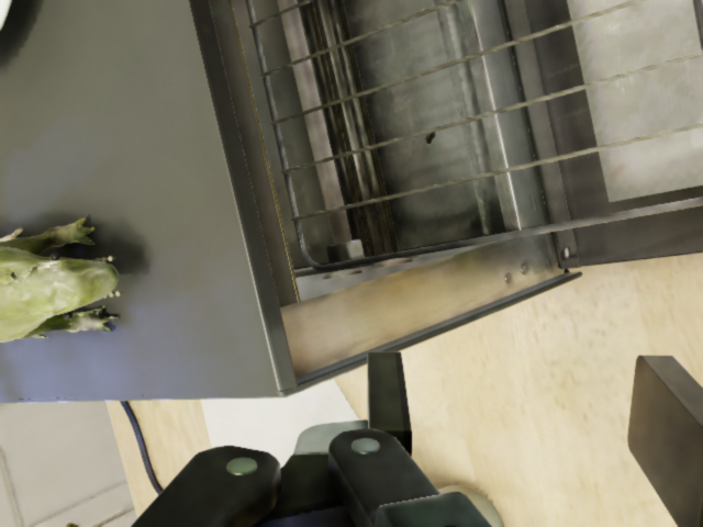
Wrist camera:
Which one is less deep in the scene, the green dinosaur toy @ (46, 281) or the wire rack @ (420, 251)? Of the green dinosaur toy @ (46, 281) and the wire rack @ (420, 251), the lower depth value goes to the green dinosaur toy.
Which one is less deep in the scene, point (179, 225) or point (18, 419)? Of point (179, 225) and point (18, 419), the lower depth value goes to point (179, 225).
Which one is less deep in the scene, point (277, 253) or point (271, 472)? Of point (277, 253) and point (271, 472), the lower depth value goes to point (271, 472).
